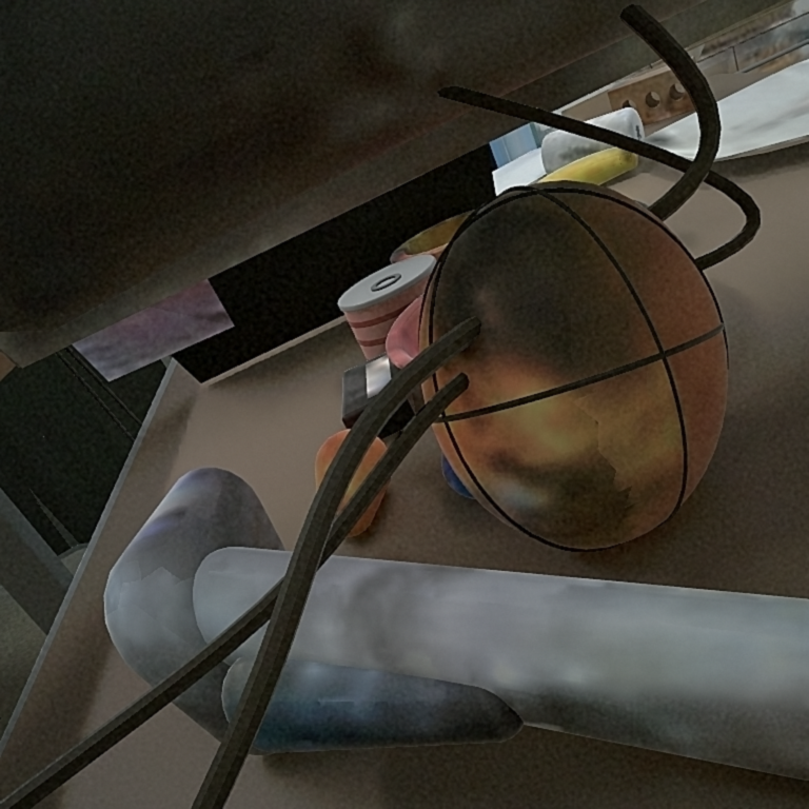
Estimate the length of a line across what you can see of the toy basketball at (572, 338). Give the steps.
Actual span: about 12.5 cm
Edges: (561, 180), (588, 551)
Span in the image = sqrt((588 - 561)^2 + (551 - 180)^2) = 372 px
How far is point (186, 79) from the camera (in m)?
0.232
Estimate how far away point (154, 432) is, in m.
0.619
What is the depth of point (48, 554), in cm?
100.6
